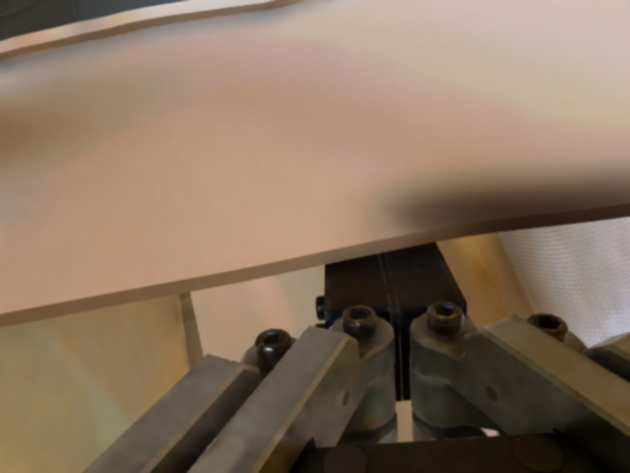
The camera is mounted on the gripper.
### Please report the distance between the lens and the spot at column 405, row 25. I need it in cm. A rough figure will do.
15 centimetres

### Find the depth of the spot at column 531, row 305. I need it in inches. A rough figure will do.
12 inches

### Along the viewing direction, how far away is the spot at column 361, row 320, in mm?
65 millimetres

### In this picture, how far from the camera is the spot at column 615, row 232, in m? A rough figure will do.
0.22 metres

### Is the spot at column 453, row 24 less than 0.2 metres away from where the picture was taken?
Yes

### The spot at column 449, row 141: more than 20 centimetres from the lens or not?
No

